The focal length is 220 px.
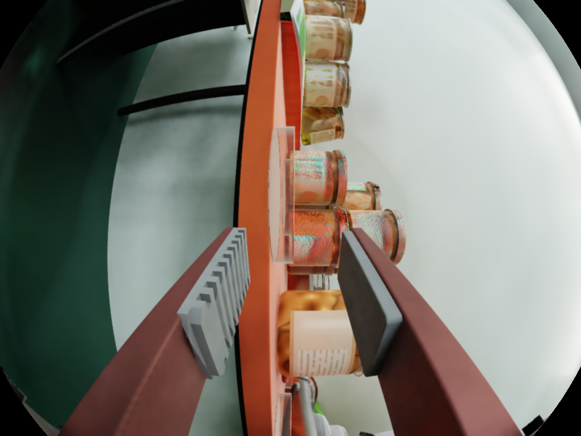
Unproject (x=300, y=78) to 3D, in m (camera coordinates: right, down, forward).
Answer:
(0.011, -0.148, 0.207)

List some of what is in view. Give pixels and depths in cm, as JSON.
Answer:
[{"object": "clear lid", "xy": [286, 151], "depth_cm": 10.4}]

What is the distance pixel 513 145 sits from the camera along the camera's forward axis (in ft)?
2.345

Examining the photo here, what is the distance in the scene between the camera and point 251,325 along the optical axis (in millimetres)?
115

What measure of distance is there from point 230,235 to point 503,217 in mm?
1135

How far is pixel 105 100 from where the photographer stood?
588 millimetres

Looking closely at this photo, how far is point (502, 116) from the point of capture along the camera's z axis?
73.5cm

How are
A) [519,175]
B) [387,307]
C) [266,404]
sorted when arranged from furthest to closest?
1. [519,175]
2. [266,404]
3. [387,307]

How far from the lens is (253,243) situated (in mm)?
120

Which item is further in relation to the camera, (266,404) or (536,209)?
(536,209)

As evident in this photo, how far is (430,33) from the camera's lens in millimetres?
799

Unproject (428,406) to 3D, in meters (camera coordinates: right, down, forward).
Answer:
(0.018, 0.025, 0.018)

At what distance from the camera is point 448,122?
2.379 feet

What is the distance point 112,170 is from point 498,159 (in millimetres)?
1702

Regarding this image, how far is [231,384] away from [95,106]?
1.136 m

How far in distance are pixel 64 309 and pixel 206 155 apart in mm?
742

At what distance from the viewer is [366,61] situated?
76.2 cm

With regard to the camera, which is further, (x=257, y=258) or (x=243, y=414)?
(x=243, y=414)
